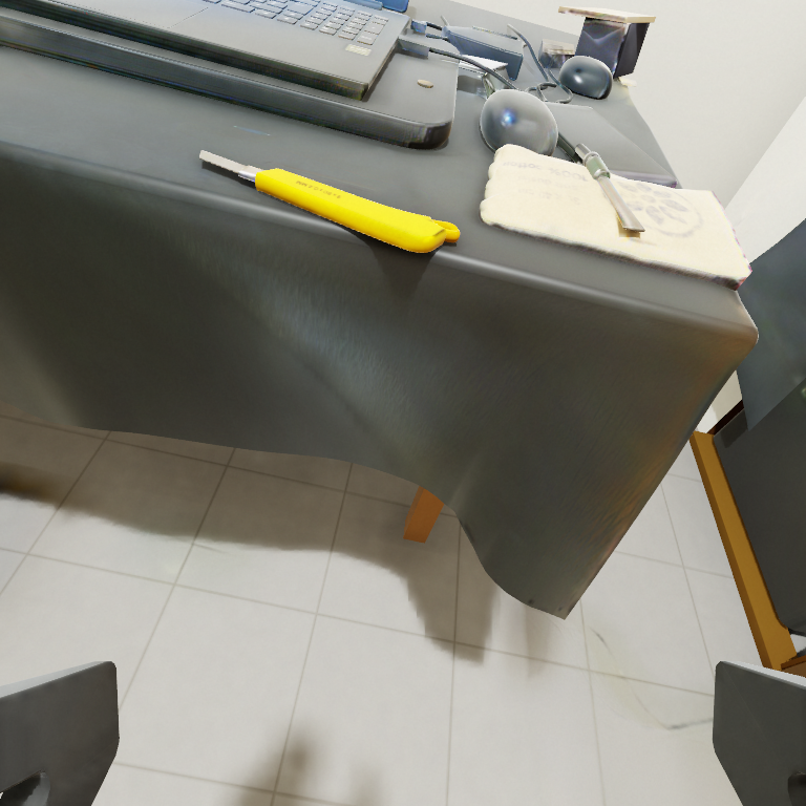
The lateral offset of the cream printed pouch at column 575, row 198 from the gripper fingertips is 0.113 m to the right.
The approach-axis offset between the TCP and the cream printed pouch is 0.270 m.
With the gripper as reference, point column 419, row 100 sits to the right.
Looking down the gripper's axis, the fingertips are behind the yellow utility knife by 0.222 m.
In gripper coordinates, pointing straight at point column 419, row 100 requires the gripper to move up.
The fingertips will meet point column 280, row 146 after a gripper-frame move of 0.085 m to the left, 0.200 m up and 0.280 m forward.
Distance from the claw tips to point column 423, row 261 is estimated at 0.255 m.
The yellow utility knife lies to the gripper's left.
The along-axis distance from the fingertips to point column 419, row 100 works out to 0.336 m.
